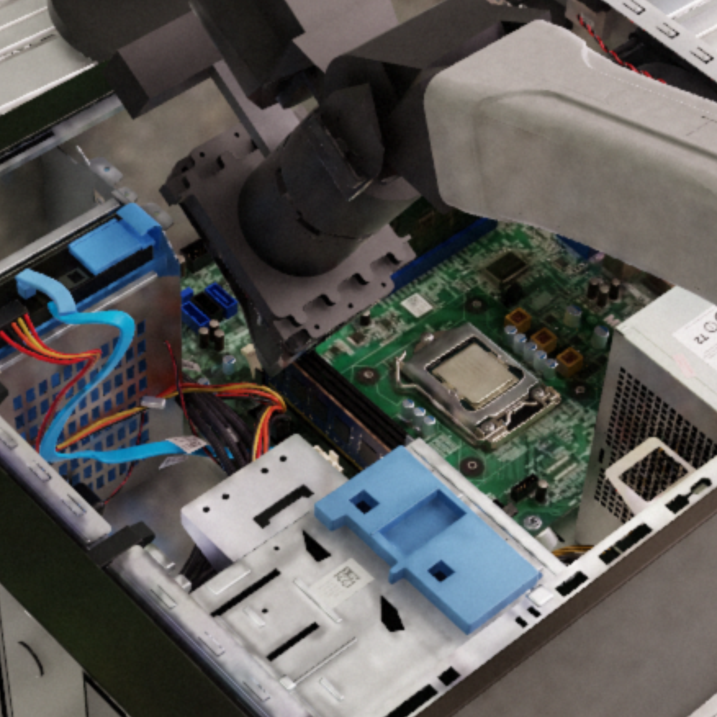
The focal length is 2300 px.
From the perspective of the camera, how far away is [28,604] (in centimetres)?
86.0

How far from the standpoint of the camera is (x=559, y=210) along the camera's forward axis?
2.704 ft

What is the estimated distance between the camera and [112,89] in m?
1.045

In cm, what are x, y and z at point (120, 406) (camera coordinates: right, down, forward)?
(-10.8, 2.2, 104.8)

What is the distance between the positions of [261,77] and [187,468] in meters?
0.242

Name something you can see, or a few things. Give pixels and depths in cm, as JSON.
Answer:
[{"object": "light-blue strip", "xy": [64, 306], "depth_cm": 95.6}, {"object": "cable", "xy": [27, 347], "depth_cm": 95.8}, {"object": "cpu chip", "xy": [472, 388], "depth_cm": 113.3}]

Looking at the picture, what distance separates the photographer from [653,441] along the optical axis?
0.954 m

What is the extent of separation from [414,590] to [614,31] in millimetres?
365

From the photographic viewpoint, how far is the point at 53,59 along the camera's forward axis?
131.7 centimetres

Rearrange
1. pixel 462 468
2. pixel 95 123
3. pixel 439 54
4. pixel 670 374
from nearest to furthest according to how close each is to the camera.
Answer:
pixel 439 54, pixel 670 374, pixel 95 123, pixel 462 468

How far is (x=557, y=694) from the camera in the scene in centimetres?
90.3

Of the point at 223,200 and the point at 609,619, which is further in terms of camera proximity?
the point at 223,200

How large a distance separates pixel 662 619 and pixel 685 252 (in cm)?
21.4

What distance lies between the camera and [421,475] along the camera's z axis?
2.994 ft

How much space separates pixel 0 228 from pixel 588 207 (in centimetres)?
36.4

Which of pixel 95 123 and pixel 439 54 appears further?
pixel 95 123

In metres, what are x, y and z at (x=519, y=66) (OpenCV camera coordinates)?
(0.059, -0.106, 0.836)

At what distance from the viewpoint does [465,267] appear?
1198 mm
